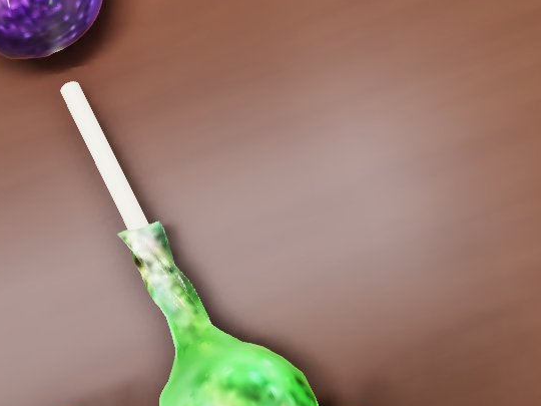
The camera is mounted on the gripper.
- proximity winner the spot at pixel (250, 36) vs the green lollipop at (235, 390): green lollipop at (235, 390)
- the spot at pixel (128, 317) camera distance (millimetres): 143
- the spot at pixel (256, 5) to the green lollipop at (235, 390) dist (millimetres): 71
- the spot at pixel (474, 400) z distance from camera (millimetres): 144
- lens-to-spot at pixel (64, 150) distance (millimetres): 145
